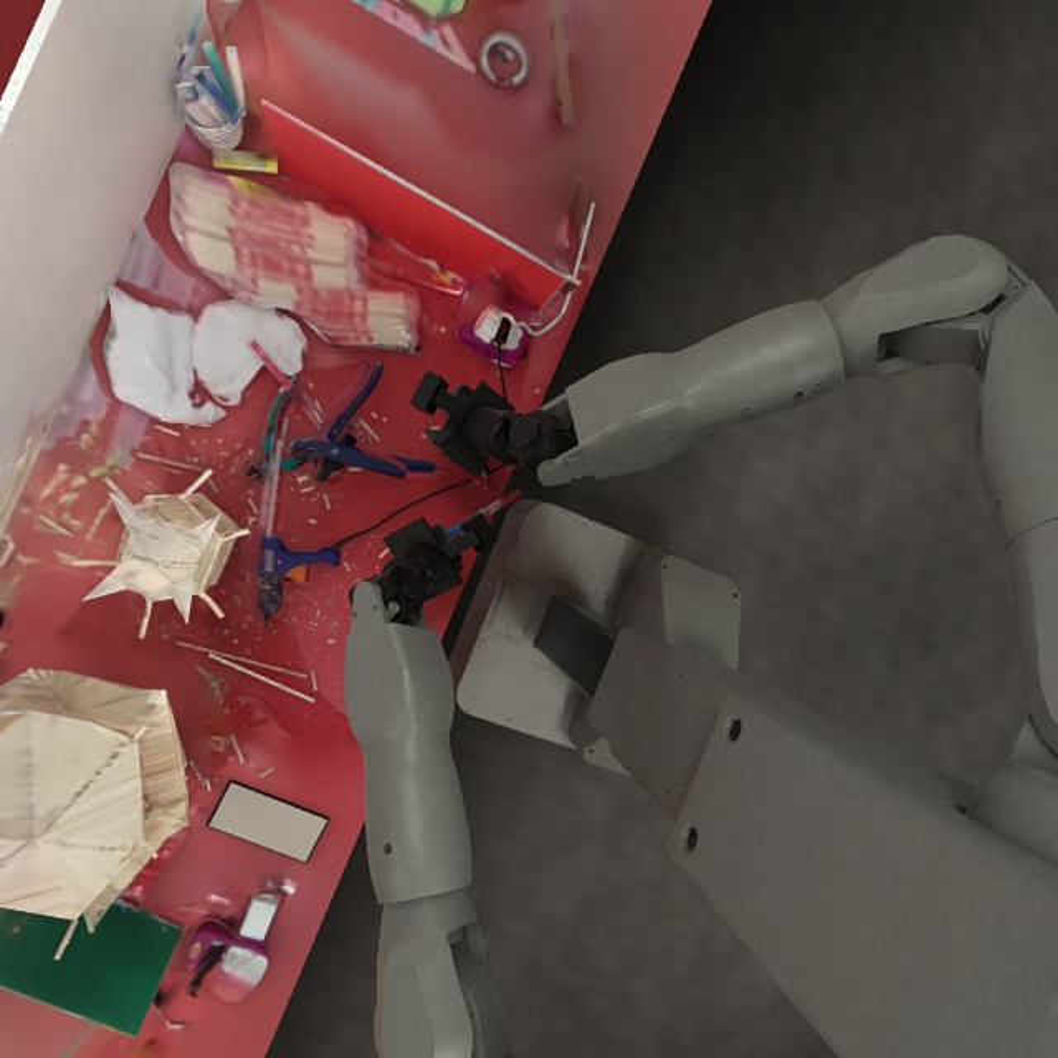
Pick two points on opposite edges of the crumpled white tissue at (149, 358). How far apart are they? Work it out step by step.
Physical span ≈ 11.0 cm
Edge pixels: (109, 372), (191, 344)
Span in pixels = sqrt((191 - 109)^2 + (372 - 344)^2) = 87 px
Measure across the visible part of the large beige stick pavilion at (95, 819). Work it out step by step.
Physical span ≈ 29.6 cm
Edge pixels: (95, 677), (95, 927)
Span in pixels = 927 - 677 = 250 px
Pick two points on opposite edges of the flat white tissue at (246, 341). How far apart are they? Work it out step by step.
Physical span ≈ 14.6 cm
Edge pixels: (193, 370), (289, 319)
Span in pixels = sqrt((289 - 193)^2 + (370 - 319)^2) = 109 px
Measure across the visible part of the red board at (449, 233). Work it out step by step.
Physical span ≈ 42.7 cm
Edge pixels: (269, 131), (560, 297)
Span in pixels = sqrt((560 - 269)^2 + (297 - 131)^2) = 335 px
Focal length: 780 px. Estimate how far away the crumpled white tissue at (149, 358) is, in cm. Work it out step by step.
Distance = focal length * physical span / span in pixels = 780 * 11.0 / 87 = 98.6 cm
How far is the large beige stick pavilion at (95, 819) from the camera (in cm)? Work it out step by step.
Distance = focal length * physical span / span in pixels = 780 * 29.6 / 250 = 92.4 cm
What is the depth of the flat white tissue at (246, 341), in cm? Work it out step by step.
Distance = focal length * physical span / span in pixels = 780 * 14.6 / 109 = 104.5 cm
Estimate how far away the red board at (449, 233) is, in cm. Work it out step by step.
Distance = focal length * physical span / span in pixels = 780 * 42.7 / 335 = 99.4 cm
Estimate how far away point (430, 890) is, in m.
0.758
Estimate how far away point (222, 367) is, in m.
1.057
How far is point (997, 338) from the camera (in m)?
0.705
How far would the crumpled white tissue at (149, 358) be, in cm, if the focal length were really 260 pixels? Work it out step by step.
Distance = focal length * physical span / span in pixels = 260 * 11.0 / 87 = 32.9 cm
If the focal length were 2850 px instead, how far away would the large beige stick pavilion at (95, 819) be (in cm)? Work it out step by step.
Distance = focal length * physical span / span in pixels = 2850 * 29.6 / 250 = 337.4 cm
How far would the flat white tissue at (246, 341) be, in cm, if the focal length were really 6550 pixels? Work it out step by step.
Distance = focal length * physical span / span in pixels = 6550 * 14.6 / 109 = 877.3 cm
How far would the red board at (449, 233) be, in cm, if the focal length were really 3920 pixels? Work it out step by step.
Distance = focal length * physical span / span in pixels = 3920 * 42.7 / 335 = 499.7 cm
